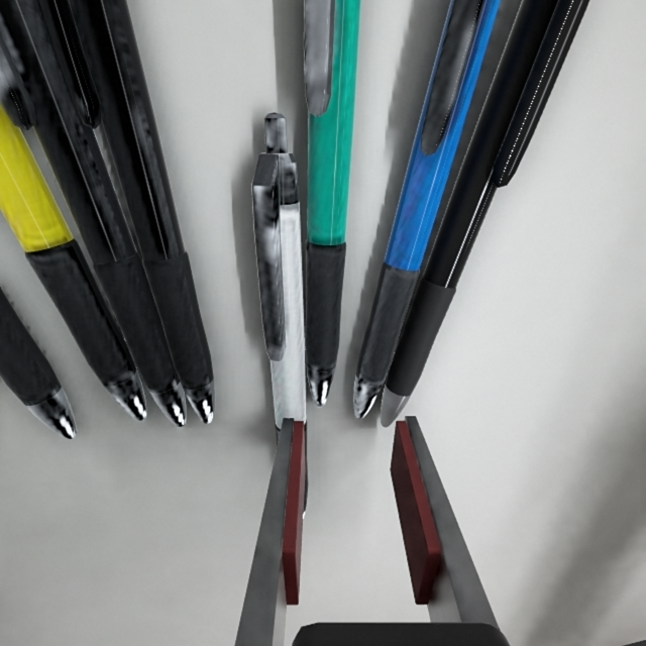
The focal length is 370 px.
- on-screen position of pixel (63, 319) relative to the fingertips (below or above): above
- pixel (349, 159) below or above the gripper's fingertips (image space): above
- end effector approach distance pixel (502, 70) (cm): 1.5
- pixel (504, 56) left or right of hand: right
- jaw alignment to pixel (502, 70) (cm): right by 3.3 and up by 10.5
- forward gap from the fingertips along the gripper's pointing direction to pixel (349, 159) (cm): 0.6
